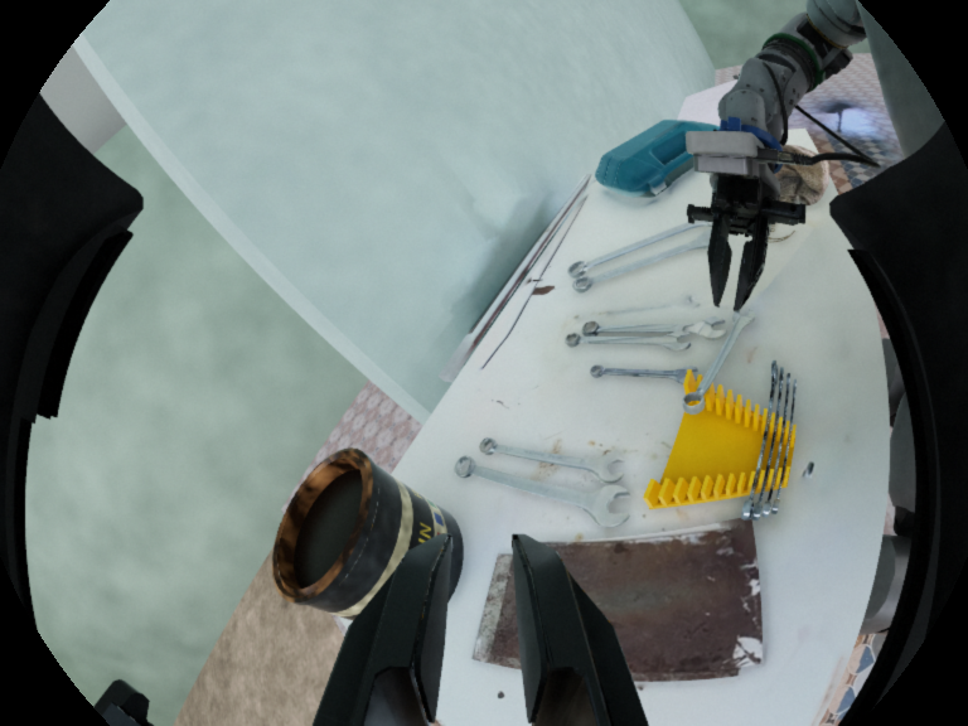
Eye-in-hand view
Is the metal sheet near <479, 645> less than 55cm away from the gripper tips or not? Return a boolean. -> True
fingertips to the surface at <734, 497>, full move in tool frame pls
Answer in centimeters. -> Right: 17.5cm; down: 6.1cm; forward: 9.3cm
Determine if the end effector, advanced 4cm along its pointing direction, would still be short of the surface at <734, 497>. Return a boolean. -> True
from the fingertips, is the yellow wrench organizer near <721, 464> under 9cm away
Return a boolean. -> False
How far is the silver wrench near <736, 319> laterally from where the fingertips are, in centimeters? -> Right: 23.8cm
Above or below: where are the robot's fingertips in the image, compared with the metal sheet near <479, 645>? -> Above
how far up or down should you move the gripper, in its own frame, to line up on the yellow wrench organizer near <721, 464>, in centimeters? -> Down: 4.6cm
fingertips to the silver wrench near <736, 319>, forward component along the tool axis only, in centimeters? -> Around 19.7cm
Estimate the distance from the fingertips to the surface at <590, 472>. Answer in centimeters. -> Around 21.7cm
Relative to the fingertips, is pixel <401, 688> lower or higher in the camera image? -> Lower
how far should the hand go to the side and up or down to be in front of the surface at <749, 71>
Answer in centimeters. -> Right: 23.1cm; up: 28.5cm
